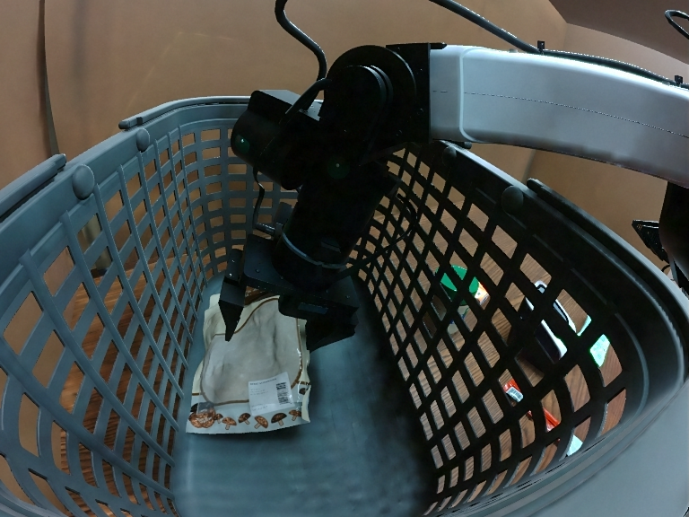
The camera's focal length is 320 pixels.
How far is the grey plastic basket at (x=357, y=414) located from pixel (x=528, y=73)? Roughly is fine. -> ~12 in
Please verify whether the lens is less than 22 in from the grey plastic basket at (x=357, y=414). -> Yes.
Depth comparison between pixel (x=440, y=323) and pixel (x=224, y=224): which is farther? -> Pixel (x=224, y=224), I'd say.
whether pixel (x=109, y=176) is farther from the viewer than pixel (x=528, y=73) -> Yes.
Give me the depth of pixel (x=323, y=318). Roughly is fine. -> Maybe 10 in.
Depth estimate for pixel (x=514, y=270), please. Roughly is fine. -> Close to 7 in.
Estimate the camera's range to pixel (x=456, y=83). Roughly is fine. -> The depth is 5 in.
